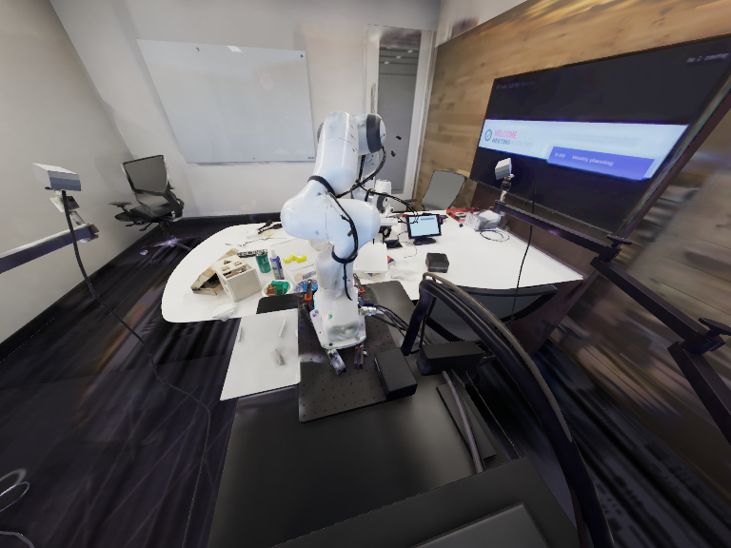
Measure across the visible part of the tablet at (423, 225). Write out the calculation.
Actual span ≈ 21.8 cm
Endpoints: (422, 214), (425, 244)
Span in pixels = √((425 - 422)² + (244 - 214)²) = 30 px
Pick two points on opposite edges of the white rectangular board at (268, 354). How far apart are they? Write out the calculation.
Actual span ≈ 19.8 cm
Endpoints: (231, 355), (297, 354)
Span in pixels = √((297 - 231)² + (355 - 354)²) = 66 px
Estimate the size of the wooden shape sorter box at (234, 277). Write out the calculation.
Actual span ≈ 18.5 cm
Endpoints: (221, 284), (255, 268)
Span in pixels = √((255 - 221)² + (284 - 268)²) = 38 px
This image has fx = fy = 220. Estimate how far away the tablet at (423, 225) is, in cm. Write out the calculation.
Depth = focal length × actual span / span in pixels = 220 × 21.8 / 30 = 159.9 cm
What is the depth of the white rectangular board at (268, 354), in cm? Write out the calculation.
Depth = focal length × actual span / span in pixels = 220 × 19.8 / 66 = 66.0 cm
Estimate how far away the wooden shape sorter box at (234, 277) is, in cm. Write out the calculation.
Depth = focal length × actual span / span in pixels = 220 × 18.5 / 38 = 107.1 cm
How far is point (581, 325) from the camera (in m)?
1.617
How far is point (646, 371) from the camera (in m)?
1.303
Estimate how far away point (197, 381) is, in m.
1.503
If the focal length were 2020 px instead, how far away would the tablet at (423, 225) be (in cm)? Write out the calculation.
Depth = focal length × actual span / span in pixels = 2020 × 21.8 / 30 = 1467.9 cm
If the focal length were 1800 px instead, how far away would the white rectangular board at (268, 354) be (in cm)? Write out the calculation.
Depth = focal length × actual span / span in pixels = 1800 × 19.8 / 66 = 540.0 cm
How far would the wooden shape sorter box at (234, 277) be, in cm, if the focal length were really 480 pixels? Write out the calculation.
Depth = focal length × actual span / span in pixels = 480 × 18.5 / 38 = 233.7 cm
